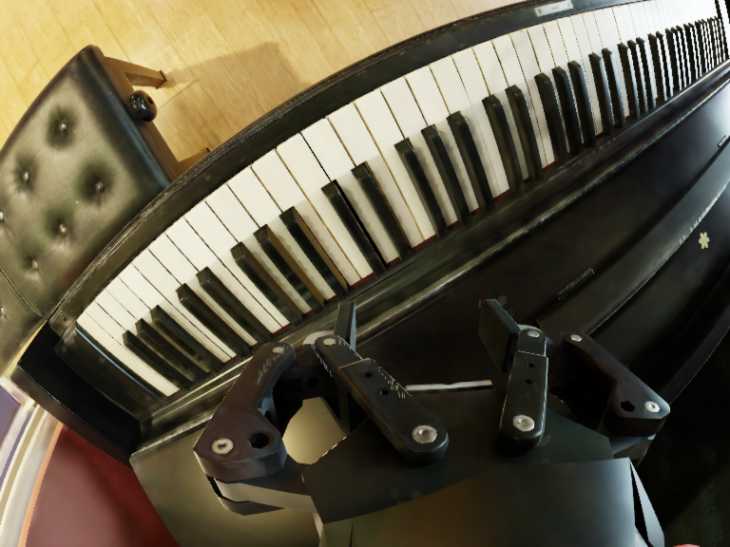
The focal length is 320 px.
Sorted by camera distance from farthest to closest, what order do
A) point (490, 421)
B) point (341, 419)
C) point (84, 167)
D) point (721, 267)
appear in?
point (84, 167)
point (721, 267)
point (341, 419)
point (490, 421)

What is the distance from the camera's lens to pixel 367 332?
0.825ft

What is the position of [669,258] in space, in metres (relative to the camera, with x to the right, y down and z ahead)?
(0.293, -0.014, 0.211)

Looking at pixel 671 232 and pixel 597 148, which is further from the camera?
pixel 597 148

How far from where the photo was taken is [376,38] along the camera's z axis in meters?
0.80

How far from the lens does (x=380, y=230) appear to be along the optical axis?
0.29 m

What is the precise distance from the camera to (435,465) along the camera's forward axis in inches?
2.55

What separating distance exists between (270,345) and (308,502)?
62 mm

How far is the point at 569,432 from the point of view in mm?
69

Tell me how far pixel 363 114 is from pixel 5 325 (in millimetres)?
952

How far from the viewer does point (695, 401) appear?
16.9 centimetres

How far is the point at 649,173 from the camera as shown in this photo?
22.6 centimetres

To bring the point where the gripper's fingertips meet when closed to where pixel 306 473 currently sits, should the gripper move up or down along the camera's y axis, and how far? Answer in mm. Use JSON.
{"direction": "down", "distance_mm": 26}

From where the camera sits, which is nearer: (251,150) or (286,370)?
(286,370)

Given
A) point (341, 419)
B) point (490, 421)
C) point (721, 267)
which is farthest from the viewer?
point (721, 267)

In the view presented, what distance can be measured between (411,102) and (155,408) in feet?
1.43

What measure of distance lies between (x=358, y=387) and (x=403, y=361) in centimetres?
16.2

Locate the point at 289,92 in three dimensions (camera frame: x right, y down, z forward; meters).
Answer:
(-0.223, -0.535, 0.830)

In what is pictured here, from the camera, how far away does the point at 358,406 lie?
9.7cm

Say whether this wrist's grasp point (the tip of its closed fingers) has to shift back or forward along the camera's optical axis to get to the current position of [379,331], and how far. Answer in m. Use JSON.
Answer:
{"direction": "forward", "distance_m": 0.078}

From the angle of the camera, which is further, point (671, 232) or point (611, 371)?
point (671, 232)

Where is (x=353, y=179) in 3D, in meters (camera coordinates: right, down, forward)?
(-0.010, -0.077, 0.258)

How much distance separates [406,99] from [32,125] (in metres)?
0.64

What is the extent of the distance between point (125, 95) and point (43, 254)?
0.35 m

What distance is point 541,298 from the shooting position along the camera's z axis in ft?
0.76

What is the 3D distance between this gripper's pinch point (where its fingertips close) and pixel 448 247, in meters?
0.14

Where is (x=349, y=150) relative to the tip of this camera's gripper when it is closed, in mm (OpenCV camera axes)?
(-41, -119, 75)
